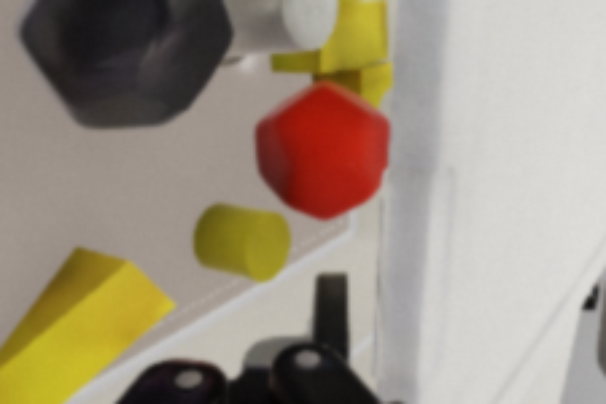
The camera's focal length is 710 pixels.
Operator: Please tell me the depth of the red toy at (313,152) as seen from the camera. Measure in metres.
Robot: Approximately 0.288 m.
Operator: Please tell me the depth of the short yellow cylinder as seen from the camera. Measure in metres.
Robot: Approximately 0.284 m.
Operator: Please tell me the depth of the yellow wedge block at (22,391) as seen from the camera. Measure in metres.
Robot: Approximately 0.230 m.
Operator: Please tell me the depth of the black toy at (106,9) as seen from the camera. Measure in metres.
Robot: Approximately 0.190 m.
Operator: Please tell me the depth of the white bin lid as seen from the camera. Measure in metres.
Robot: Approximately 0.237 m.
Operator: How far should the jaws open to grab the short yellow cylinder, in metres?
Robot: Roughly 0.027 m.
